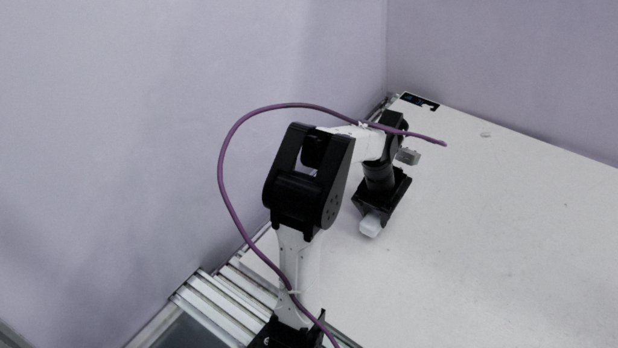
(1) What's the range from the camera to the spot at pixel column 519, row 40, in centimeters? Roughly is fine. Just the number.
Solution: 109
(2) I'd like the distance from the camera to the spot at pixel column 550, row 148. [centimeters] Roughly is fine. Just the number.
Solution: 117
(3) Need depth of the spot at pixel column 433, row 69 from the camera. [centimeters] Roughly is fine. Just the number.
Solution: 130
(4) The spot at pixel column 581, row 183 vs the spot at pixel column 552, row 283: how much deeper into the scene is the first, in centimeters? Roughly is fine. Just the number.
Solution: 16
(5) Depth of the spot at pixel column 503, row 255 from the viewer, in centimeters? Roughly is fine. Just the number.
Solution: 98
(6) What is the true 3D distance from the spot at pixel column 433, row 69 to the spot at pixel column 552, row 283, in centimeters? Roughly is fine. Just the number.
Solution: 64
(7) What is the direct line distance between the spot at pixel column 428, row 171 and the spot at pixel column 581, row 183, in centimeters? Roughly is fine. Just the number.
Solution: 34
